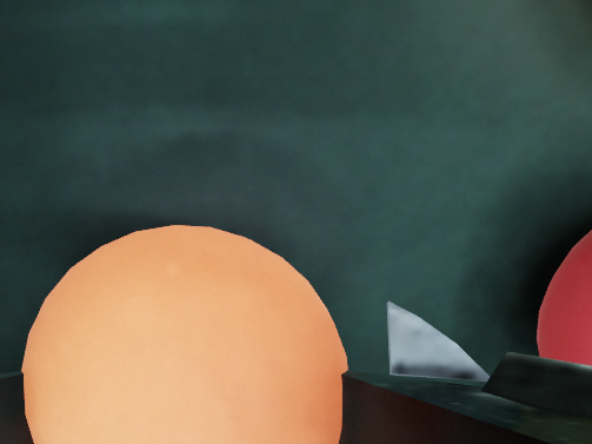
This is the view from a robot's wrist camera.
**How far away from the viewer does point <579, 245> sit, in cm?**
9.8 cm

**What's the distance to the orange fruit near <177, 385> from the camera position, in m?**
0.058 m

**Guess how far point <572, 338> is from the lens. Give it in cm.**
9.0 cm

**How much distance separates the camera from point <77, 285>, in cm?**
6.9 cm

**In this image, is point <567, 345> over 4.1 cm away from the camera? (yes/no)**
yes

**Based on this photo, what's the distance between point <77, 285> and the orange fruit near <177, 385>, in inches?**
0.9 in

